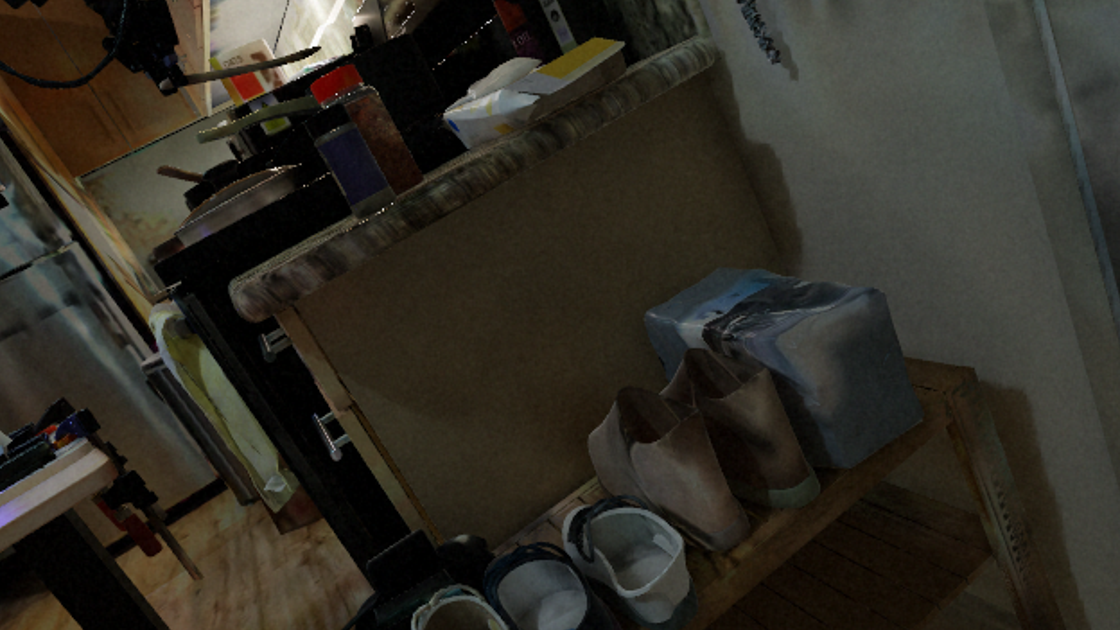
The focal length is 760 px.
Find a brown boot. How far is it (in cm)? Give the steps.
Position in the image: (629, 451)
Edges: (601, 423), (741, 504)
Apparent size = sqrt((741 - 601)**2 + (504 - 423)**2) = 162 px
Actual size ~ 16.3 cm
Distance = focal length * actual size / apparent size = 760 * 16.3 / 162 = 76.5 cm
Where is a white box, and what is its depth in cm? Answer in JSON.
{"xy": [586, 65], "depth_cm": 78.3}
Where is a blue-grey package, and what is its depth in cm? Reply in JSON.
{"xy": [851, 383], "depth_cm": 69.6}
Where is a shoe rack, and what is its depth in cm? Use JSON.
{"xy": [903, 560], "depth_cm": 89.7}
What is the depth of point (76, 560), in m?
0.888
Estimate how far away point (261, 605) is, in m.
2.127
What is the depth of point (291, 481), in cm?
109.8
